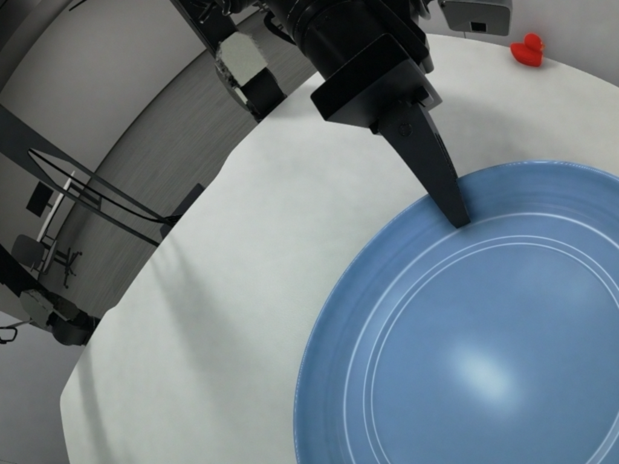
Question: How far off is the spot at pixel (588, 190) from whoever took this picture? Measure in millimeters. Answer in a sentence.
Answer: It's roughly 77 millimetres from the lens.

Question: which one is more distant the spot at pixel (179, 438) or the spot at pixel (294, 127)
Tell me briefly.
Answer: the spot at pixel (294, 127)

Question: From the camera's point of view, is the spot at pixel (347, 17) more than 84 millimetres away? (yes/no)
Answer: yes

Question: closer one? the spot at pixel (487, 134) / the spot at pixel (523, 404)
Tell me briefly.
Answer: The spot at pixel (523, 404), by the look of it.

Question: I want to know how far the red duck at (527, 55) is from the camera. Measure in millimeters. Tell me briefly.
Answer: Approximately 225 millimetres.

